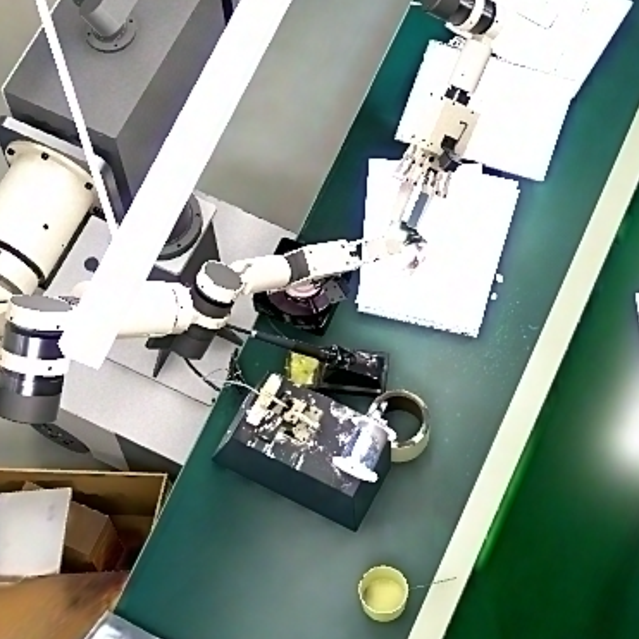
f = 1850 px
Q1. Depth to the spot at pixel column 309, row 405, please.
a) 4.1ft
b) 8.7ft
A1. b)

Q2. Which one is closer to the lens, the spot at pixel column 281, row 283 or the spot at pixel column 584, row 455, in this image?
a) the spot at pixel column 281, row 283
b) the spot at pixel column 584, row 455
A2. a)

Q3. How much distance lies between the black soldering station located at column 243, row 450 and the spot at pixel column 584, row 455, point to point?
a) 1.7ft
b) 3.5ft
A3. a)

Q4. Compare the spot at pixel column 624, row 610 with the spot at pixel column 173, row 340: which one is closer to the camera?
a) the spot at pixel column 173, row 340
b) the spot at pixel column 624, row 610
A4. a)

